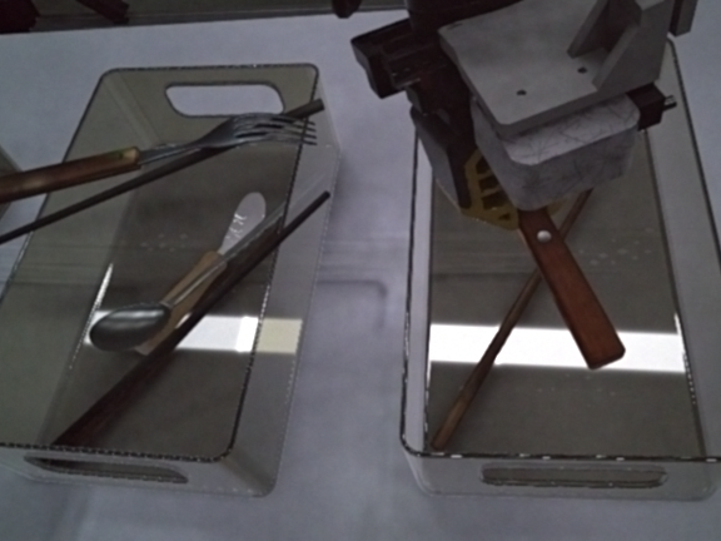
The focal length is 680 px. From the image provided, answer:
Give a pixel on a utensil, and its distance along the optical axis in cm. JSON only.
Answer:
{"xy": [252, 208], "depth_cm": 46.9}

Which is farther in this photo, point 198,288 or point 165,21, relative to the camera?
point 165,21

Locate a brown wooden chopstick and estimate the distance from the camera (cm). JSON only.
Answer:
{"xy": [458, 413], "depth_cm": 37.2}

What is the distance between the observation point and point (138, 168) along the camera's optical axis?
16.02 inches

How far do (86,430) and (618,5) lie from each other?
359 millimetres

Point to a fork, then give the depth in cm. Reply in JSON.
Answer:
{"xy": [79, 173], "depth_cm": 40.7}

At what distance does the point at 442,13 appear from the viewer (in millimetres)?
250

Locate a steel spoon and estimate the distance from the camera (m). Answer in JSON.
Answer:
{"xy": [114, 337], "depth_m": 0.413}

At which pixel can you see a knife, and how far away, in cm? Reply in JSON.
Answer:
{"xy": [598, 346], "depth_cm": 27.6}

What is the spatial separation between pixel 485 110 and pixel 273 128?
212 mm

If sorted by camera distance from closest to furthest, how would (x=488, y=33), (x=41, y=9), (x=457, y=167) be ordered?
1. (x=488, y=33)
2. (x=457, y=167)
3. (x=41, y=9)

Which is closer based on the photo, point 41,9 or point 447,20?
point 447,20

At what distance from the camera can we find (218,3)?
5.417 feet

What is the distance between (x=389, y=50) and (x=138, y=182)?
19.7 centimetres

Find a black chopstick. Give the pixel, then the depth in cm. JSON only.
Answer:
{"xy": [184, 328], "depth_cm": 37.7}

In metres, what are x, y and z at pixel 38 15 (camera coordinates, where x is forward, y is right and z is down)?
(1.681, -0.772, -0.612)

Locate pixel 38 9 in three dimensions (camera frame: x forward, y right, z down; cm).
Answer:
(173.7, -79.8, -64.8)

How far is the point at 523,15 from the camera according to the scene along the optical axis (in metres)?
0.23

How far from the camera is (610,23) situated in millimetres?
198

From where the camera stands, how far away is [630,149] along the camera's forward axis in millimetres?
207

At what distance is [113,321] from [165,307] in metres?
0.03

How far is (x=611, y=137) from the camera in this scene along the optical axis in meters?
0.20

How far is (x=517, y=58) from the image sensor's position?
0.695 ft
